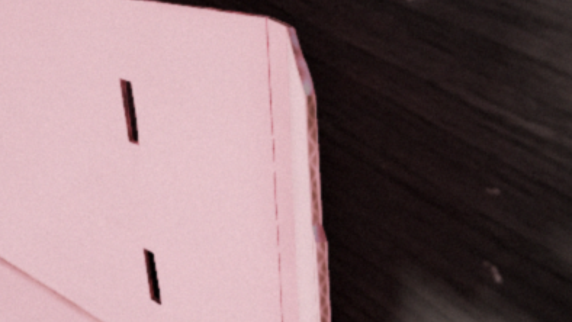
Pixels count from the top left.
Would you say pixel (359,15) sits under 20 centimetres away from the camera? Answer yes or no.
yes
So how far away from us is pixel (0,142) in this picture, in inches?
7.6 inches
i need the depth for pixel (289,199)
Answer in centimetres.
12.3 centimetres
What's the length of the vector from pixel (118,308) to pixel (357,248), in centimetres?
8.1 centimetres
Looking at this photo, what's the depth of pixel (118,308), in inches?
7.2 inches
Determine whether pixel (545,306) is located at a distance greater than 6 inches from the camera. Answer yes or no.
no
